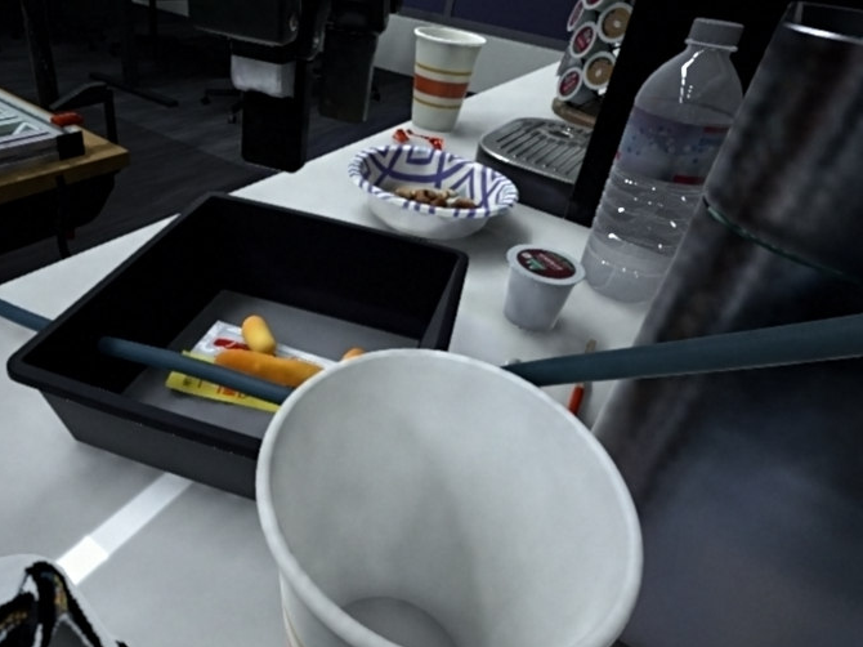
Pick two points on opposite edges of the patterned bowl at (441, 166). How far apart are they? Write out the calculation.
True size: about 13.2 cm
Edge pixels: (349, 173), (504, 212)
Apparent size = sqrt((504 - 349)^2 + (212 - 173)^2) = 160 px
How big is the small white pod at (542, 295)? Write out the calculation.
True size: about 5.8 cm
Edge pixels: (539, 332), (547, 247)
Apparent size = sqrt((547 - 539)^2 + (332 - 247)^2) = 85 px
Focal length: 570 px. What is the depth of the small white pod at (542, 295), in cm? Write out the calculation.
Depth = focal length * true size / apparent size = 570 * 5.8 / 85 = 38.9 cm
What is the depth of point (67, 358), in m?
0.256
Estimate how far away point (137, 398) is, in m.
0.287
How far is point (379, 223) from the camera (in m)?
0.491
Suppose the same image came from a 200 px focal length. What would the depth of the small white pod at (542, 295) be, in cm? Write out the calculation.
Depth = focal length * true size / apparent size = 200 * 5.8 / 85 = 13.6 cm
